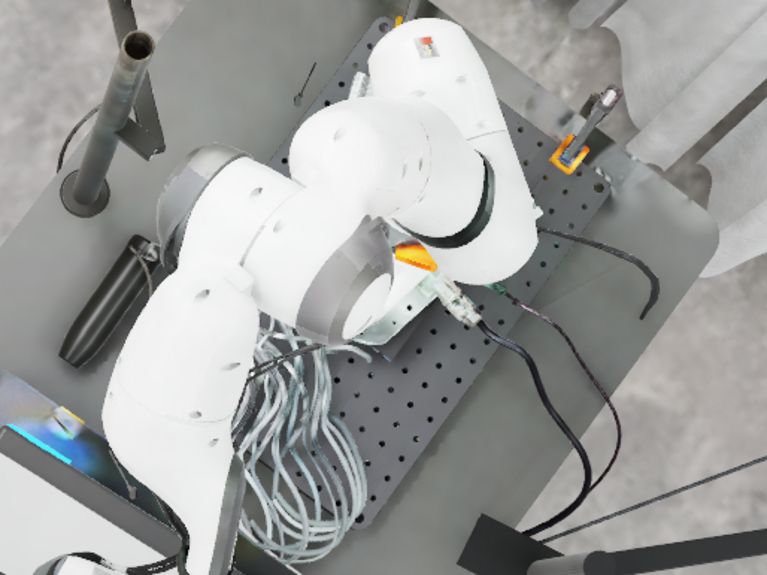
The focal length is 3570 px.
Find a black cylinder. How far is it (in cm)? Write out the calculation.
Location: (82, 335)
Endpoints: (67, 364), (151, 241)
Size in the image = √((151 - 67)² + (364 - 241)²) = 149 px
True size ≈ 15.1 cm
Depth = focal length × true size / size in the image = 3570 × 15.1 / 149 = 361.8 cm
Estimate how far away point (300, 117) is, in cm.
373.1
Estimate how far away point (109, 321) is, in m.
3.646
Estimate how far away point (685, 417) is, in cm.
466.7
